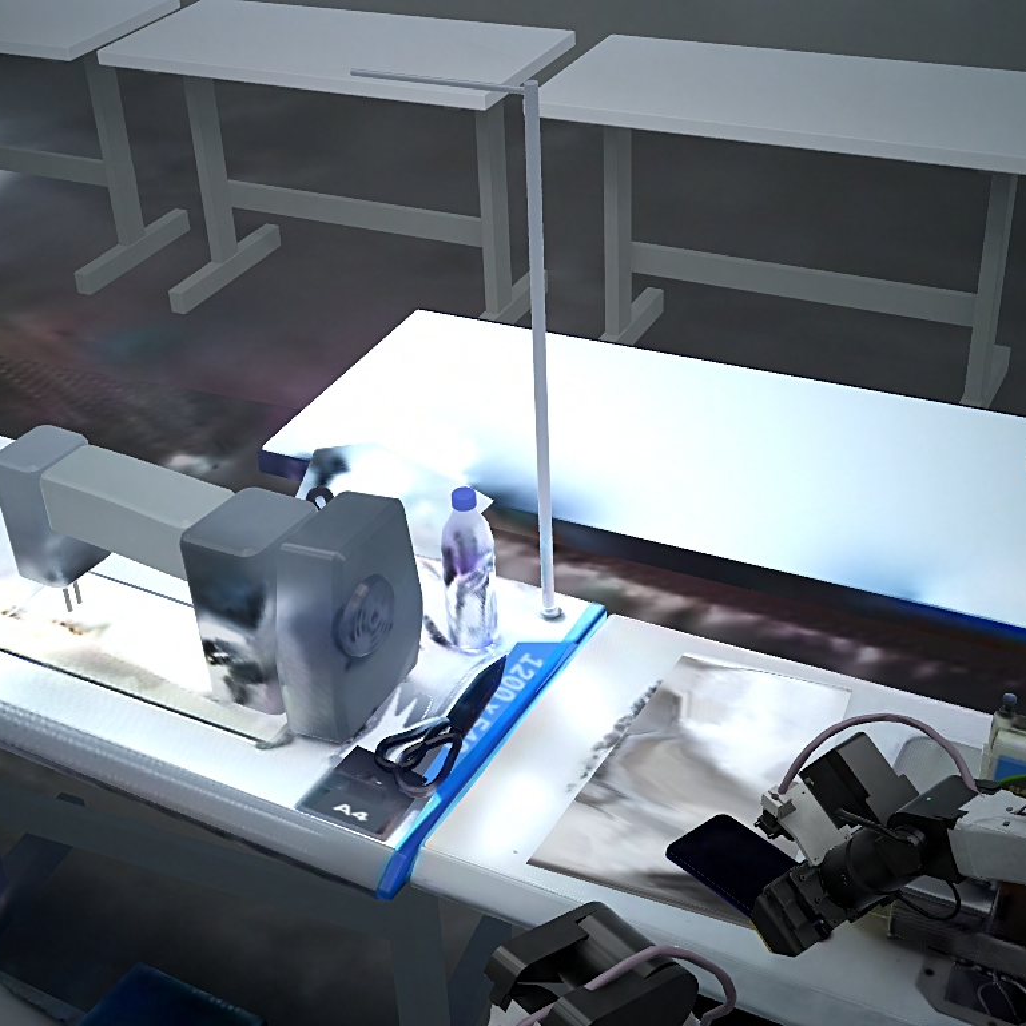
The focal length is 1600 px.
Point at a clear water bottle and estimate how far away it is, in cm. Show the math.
Location: (473, 617)
Edge pixels: (443, 580), (495, 577)
Span in the image = sqrt((495 - 443)^2 + (580 - 577)^2) = 52 px
Real span ≈ 6.6 cm
Distance from the camera = focal length * real span / span in the image = 1600 * 6.6 / 52 = 203.1 cm
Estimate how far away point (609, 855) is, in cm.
174.5
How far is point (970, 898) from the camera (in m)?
1.525
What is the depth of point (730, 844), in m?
1.590
